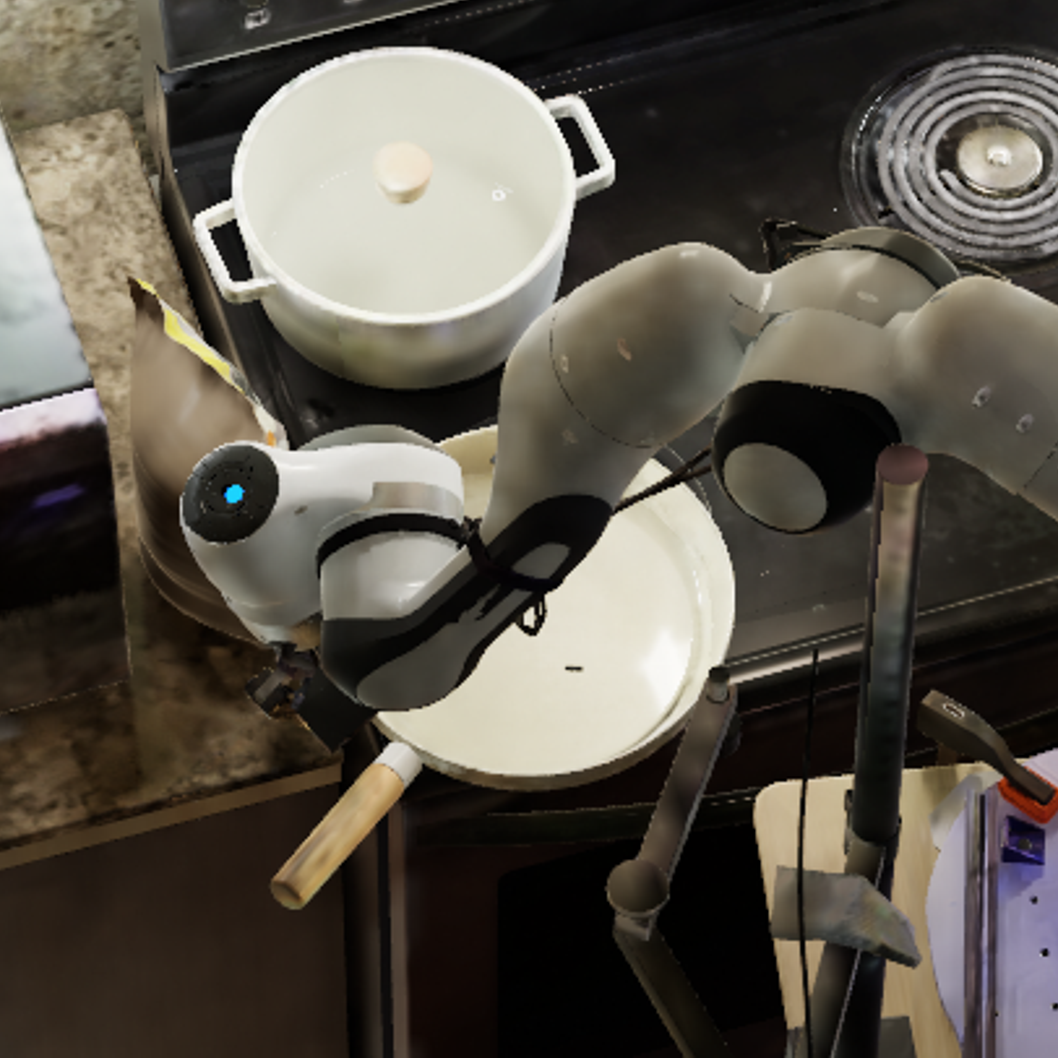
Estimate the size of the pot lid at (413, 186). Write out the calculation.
True span ~ 24.7 cm
Endpoints: (232, 186), (572, 186)
Span in pixels = 572 - 232 = 340 px
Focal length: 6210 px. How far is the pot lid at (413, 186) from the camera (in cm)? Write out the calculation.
Depth = focal length * true span / span in pixels = 6210 * 24.7 / 340 = 451.1 cm
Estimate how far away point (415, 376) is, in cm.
450.9
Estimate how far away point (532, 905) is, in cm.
456.5
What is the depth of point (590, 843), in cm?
451.5
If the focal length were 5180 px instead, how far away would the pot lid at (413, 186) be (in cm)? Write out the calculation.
Depth = focal length * true span / span in pixels = 5180 * 24.7 / 340 = 376.3 cm
